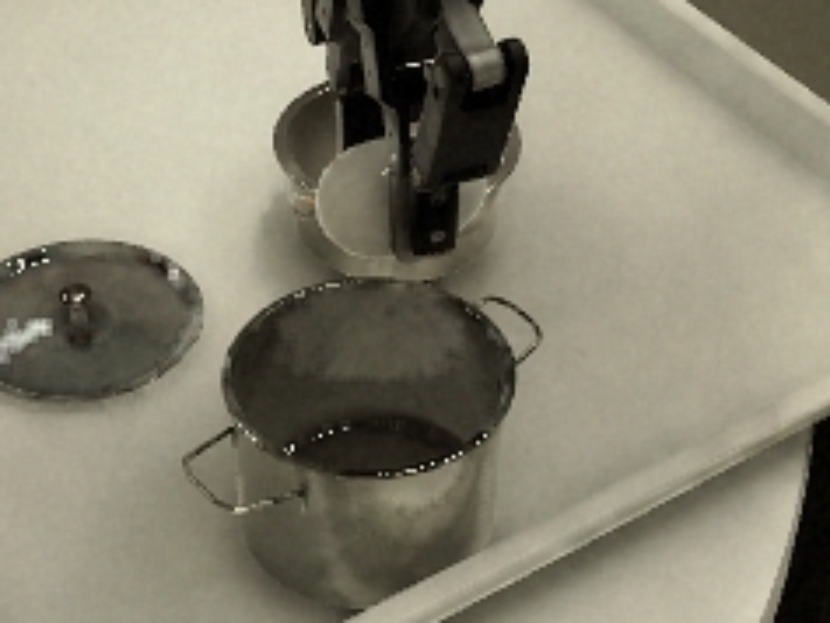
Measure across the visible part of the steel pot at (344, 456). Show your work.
Physical size ≈ 11.3 cm
Opposite edges: (312, 598), (393, 276)
Size in the image = √((393 - 312)² + (598 - 276)²) = 332 px
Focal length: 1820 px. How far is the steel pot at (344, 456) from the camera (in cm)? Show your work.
Distance from the camera = focal length × physical size / size in the image = 1820 × 11.3 / 332 = 61.9 cm
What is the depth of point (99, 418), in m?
0.665
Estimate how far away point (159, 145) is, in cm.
79.7
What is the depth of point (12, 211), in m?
0.752
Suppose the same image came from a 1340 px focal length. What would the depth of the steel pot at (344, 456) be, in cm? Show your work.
Distance from the camera = focal length × physical size / size in the image = 1340 × 11.3 / 332 = 45.6 cm
